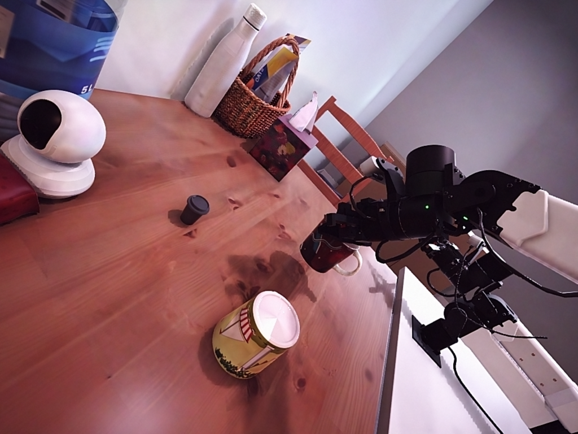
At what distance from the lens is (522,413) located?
0.58m

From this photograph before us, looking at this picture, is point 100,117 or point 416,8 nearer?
point 100,117

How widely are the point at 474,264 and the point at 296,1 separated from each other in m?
0.76

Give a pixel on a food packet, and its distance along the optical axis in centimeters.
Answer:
(263, 86), 73.6 centimeters

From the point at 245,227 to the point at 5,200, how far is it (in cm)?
33.6

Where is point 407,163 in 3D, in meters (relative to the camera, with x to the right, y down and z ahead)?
(0.163, -0.073, 0.400)

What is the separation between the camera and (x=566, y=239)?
0.817 feet

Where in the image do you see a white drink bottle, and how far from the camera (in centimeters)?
[223,74], 65.0 centimeters

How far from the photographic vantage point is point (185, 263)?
0.41 m

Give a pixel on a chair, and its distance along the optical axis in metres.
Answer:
[357, 131], 1.327 metres

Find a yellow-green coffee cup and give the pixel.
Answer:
[240,348]

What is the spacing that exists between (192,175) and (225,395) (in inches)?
14.44

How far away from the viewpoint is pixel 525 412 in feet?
1.89

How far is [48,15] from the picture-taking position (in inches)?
10.39

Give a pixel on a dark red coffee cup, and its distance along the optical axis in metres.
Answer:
(329,252), 0.494 metres

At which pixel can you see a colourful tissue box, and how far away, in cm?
(290,134), 71.7 cm

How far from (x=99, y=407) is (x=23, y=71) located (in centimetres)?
32.4

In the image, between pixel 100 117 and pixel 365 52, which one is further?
pixel 365 52

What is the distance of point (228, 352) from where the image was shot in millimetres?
336

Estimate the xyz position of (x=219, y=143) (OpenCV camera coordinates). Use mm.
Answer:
(-165, -174, 691)

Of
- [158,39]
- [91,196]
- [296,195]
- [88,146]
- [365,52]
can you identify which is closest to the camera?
[88,146]

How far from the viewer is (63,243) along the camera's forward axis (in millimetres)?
315

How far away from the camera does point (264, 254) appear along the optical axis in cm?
53.6
